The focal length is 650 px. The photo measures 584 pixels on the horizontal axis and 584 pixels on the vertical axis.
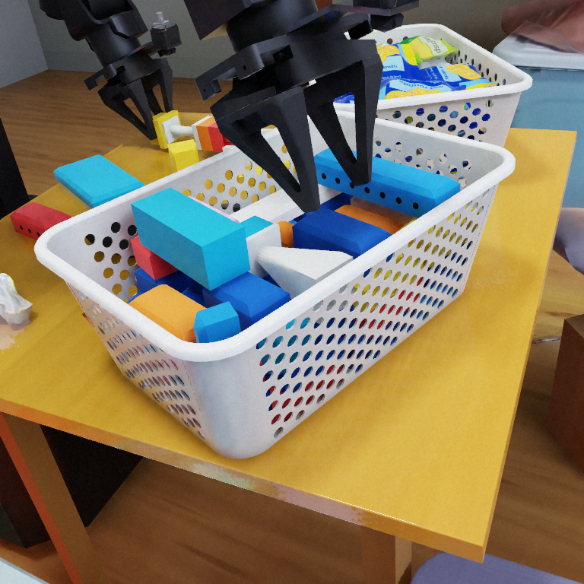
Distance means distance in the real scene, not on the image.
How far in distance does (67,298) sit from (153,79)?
0.390 metres

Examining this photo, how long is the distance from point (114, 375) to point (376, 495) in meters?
0.220

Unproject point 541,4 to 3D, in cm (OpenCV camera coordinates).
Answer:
(66.3, -76.6, 172.5)

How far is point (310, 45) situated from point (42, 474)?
1.848ft

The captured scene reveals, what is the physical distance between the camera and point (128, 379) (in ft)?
1.574

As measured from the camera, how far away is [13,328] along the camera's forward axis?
0.551m

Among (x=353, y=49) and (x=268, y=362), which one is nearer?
(x=268, y=362)

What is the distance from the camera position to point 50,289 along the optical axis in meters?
0.597

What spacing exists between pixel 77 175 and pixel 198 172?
0.329m

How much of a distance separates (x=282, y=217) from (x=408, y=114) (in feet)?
0.601

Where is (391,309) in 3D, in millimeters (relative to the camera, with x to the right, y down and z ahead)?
(71, 13, 462)

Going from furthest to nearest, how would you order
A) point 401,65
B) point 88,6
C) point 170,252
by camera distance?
1. point 88,6
2. point 401,65
3. point 170,252

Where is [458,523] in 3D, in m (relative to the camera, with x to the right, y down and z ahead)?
(0.090, 0.126, 0.353)

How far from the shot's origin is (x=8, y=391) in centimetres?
48.1

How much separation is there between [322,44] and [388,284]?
153 millimetres

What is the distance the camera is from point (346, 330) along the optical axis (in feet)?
1.344

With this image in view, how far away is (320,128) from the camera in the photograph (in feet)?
1.463

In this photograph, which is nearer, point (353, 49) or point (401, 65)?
point (353, 49)

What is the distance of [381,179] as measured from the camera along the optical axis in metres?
0.506

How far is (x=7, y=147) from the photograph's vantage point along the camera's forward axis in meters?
1.019

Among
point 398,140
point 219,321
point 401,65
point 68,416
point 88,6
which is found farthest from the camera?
point 88,6

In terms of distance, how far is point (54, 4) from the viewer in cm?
80.9
